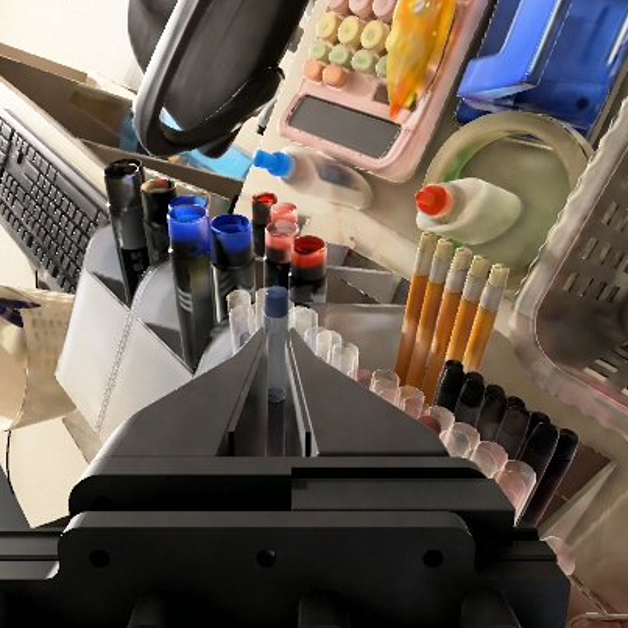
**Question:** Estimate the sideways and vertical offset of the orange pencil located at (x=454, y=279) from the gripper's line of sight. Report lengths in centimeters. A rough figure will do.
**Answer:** Shift 7 centimetres right and 1 centimetre up.

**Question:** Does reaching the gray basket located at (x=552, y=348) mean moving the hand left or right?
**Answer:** It's right for the gray basket located at (x=552, y=348).

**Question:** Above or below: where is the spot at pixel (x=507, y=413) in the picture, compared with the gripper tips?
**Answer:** The spot at pixel (x=507, y=413) appears below the gripper tips in the picture.

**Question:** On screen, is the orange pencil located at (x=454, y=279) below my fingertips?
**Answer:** No.

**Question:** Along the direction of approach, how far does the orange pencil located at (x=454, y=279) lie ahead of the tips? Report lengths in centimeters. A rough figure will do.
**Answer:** Still 5 centimetres.

